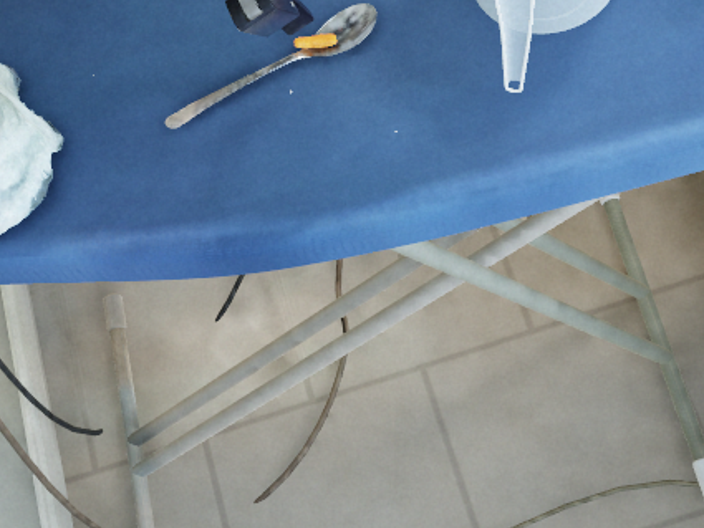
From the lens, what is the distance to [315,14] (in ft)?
3.150

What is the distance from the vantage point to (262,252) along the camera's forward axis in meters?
0.897

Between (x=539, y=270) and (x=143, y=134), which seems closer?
(x=143, y=134)

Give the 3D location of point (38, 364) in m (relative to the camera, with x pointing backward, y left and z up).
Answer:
(-1.855, 0.451, -0.145)

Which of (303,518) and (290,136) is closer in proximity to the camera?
(290,136)

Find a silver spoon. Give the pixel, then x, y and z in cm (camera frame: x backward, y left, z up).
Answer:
(350,25), at (-94.6, 0.1, 17.6)

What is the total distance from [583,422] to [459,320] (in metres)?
0.220

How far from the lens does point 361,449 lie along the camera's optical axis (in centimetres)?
176.5

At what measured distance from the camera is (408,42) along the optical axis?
93.7cm

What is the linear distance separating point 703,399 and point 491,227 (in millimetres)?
375

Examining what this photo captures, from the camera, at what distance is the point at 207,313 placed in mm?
1873

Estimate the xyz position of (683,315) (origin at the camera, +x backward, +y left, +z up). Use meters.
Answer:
(-1.775, -0.449, -0.069)

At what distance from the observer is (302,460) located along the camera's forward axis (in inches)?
69.68

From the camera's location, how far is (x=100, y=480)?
70.80 inches

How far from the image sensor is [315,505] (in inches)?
68.65

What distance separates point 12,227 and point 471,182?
12.90 inches

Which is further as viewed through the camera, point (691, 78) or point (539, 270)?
point (539, 270)

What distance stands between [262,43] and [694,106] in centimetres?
31.4
